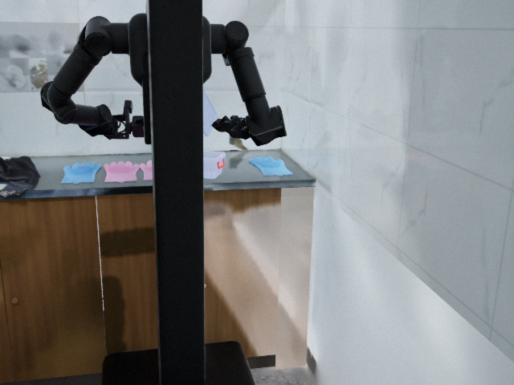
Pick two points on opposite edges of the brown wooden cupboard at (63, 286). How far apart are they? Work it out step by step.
Actual size: about 36.9 cm
Opposite edges: (4, 291), (101, 284)
Size in the image = sqrt((101 - 4)^2 + (291 - 284)^2) = 97 px
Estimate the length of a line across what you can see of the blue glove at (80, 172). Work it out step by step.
Actual size: about 12.8 cm
Opposite edges: (64, 172), (95, 172)
Size in the image = 95 - 64 = 31 px
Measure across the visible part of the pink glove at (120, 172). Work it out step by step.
Actual size: about 12.6 cm
Opposite edges: (106, 172), (136, 172)
Size in the image = 136 - 106 = 30 px
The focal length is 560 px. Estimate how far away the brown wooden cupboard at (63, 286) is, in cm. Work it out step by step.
Depth = focal length * actual size / size in the image = 560 * 36.9 / 97 = 213.0 cm
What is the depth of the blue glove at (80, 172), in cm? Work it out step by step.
Depth = focal length * actual size / size in the image = 560 * 12.8 / 31 = 231.2 cm
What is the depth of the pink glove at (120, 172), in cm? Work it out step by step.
Depth = focal length * actual size / size in the image = 560 * 12.6 / 30 = 235.2 cm
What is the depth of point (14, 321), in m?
2.260
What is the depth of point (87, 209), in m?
2.195
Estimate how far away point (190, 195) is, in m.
1.725
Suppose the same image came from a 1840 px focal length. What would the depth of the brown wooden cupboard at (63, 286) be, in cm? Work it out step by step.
Depth = focal length * actual size / size in the image = 1840 * 36.9 / 97 = 700.0 cm
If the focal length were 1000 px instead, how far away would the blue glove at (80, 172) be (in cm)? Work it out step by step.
Depth = focal length * actual size / size in the image = 1000 * 12.8 / 31 = 412.9 cm
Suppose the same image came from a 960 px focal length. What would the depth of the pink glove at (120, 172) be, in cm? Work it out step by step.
Depth = focal length * actual size / size in the image = 960 * 12.6 / 30 = 403.2 cm
